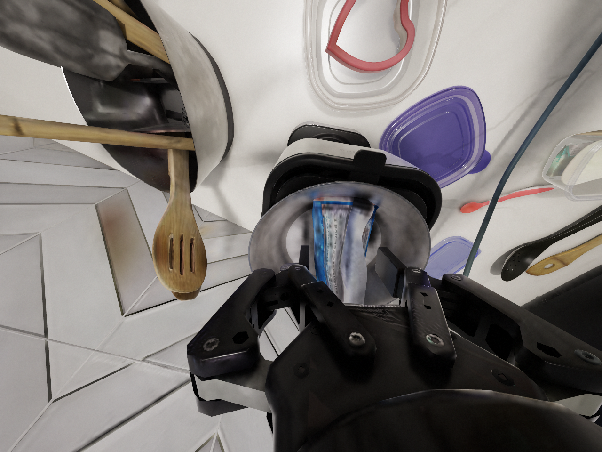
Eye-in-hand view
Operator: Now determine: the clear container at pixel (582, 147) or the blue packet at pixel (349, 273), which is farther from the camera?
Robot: the clear container
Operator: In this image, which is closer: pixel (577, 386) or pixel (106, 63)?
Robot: pixel (577, 386)
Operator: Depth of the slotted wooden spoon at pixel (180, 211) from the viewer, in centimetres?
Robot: 24.1 cm
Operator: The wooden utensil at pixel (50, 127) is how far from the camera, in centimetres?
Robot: 19.5 cm
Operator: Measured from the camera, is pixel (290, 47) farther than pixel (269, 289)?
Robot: yes
